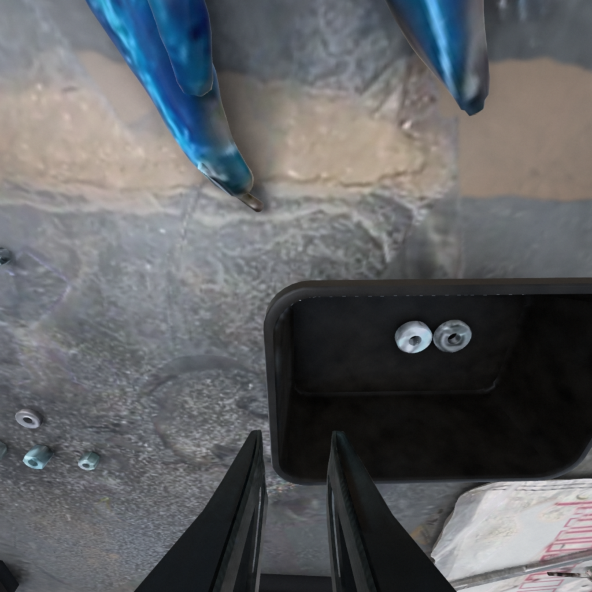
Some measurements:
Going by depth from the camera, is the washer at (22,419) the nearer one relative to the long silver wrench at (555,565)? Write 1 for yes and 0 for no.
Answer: 1
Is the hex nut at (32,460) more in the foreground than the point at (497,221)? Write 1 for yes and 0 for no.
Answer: 0
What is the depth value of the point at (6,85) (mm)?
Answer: ~141 millimeters
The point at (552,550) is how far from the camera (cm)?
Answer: ~33.5 centimeters
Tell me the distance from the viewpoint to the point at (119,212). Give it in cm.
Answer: ~16.3 centimeters
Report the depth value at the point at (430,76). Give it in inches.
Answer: ~5.5 inches
